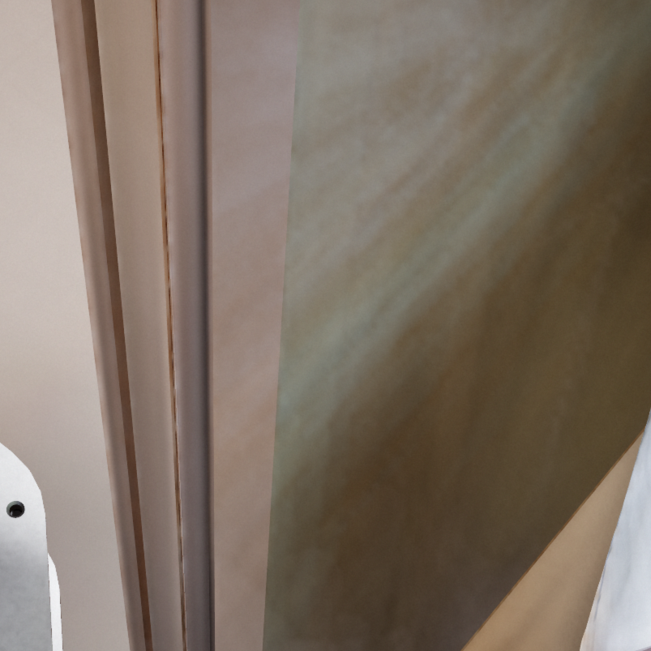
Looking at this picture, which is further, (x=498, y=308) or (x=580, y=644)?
(x=498, y=308)

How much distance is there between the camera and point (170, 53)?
11.06 inches

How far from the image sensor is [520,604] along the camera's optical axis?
1.486 ft

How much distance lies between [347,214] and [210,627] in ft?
0.402

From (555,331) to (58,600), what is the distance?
0.886 m

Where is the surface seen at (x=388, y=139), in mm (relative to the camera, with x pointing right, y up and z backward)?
(13, 37, -399)

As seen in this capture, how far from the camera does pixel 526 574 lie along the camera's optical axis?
1.497 feet

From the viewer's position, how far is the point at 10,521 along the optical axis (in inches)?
53.89

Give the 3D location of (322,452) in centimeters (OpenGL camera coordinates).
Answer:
(-0.1, -3.2, -51.1)

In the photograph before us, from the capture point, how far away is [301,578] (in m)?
0.581

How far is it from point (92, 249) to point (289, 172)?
0.150ft

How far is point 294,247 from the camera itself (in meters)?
0.392

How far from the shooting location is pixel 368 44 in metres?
0.357

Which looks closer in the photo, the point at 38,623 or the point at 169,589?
the point at 169,589

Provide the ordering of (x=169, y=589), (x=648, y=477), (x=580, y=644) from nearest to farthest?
(x=648, y=477), (x=580, y=644), (x=169, y=589)

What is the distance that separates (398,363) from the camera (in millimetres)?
520

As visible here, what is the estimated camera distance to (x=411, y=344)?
519mm

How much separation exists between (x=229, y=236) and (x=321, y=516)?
241mm

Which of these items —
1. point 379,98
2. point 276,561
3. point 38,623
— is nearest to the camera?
point 379,98

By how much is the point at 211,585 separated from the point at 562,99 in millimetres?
148

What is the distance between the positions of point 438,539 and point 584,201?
0.631 ft

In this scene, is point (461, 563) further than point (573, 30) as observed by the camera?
Yes

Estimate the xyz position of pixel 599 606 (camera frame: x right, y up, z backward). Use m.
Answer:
(0.057, -0.059, -0.418)
